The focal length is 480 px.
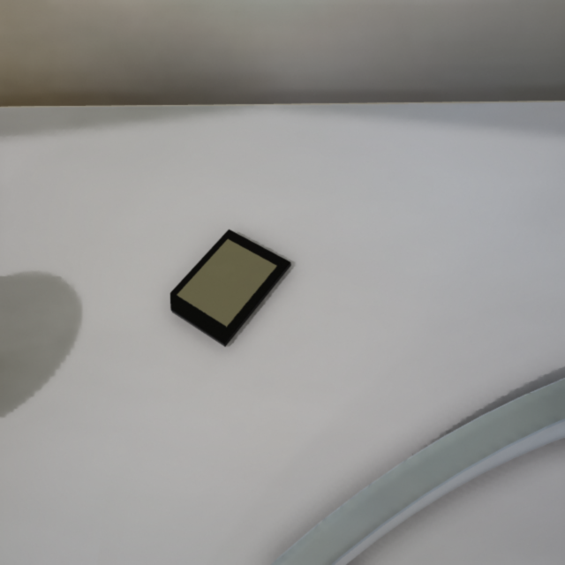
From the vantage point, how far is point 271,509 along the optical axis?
0.365ft

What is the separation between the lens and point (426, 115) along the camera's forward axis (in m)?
0.176

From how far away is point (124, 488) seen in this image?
4.59 inches

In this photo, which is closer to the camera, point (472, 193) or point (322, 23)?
point (472, 193)

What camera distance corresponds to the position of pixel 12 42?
21.6cm

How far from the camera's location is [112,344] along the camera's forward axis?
13.8cm

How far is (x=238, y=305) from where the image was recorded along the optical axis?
137 millimetres

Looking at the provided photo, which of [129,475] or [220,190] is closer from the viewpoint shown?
[129,475]

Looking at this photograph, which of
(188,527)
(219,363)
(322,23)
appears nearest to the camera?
(188,527)

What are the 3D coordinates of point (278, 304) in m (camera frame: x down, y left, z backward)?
(0.006, 0.001, -0.140)

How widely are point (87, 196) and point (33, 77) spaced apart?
4.08 inches

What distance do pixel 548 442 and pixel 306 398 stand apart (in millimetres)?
57

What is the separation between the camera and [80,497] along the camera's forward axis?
0.116 meters

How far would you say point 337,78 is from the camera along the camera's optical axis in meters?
0.216

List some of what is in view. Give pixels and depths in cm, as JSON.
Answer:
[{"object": "memory card", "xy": [236, 259], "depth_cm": 14.6}]

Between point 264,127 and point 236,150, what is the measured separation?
15mm

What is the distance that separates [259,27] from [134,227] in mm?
103

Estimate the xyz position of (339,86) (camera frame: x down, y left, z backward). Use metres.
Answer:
(-0.089, -0.026, -0.219)
